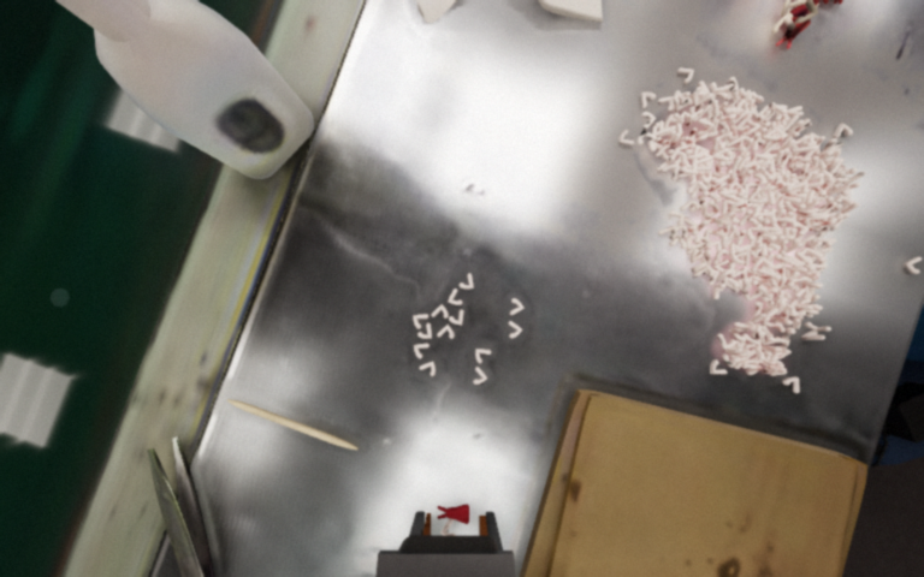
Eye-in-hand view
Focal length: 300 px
For the TCP to aim directly at point x=397, y=291, the required in-plane correction is 3 cm left and 11 cm up.
The alignment correction needed for point x=764, y=61 in the gripper frame is 15 cm right and 22 cm up.
The sideways and vertical offset from the gripper's axis to point x=371, y=13 is 4 cm left and 25 cm up.
